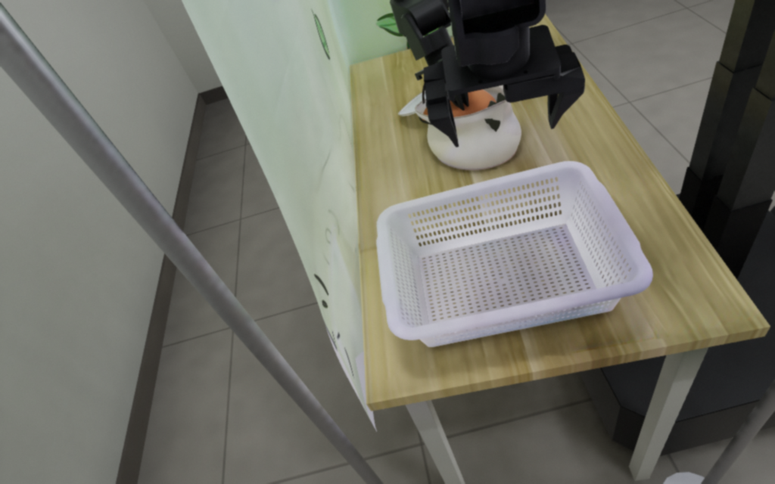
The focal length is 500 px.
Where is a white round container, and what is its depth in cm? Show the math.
Pixel: (477, 141)
Edge pixels: (434, 154), (520, 126)
Size in the image = √((520 − 434)² + (154 − 126)²) = 90 px
Real size ≈ 17.5 cm
Depth = focal length × real size ÷ size in the image = 500 × 17.5 ÷ 90 = 97.2 cm
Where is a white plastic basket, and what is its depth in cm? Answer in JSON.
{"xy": [407, 252], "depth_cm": 84.8}
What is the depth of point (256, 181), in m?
2.436
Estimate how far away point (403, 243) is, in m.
0.852
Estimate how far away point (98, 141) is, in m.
0.323
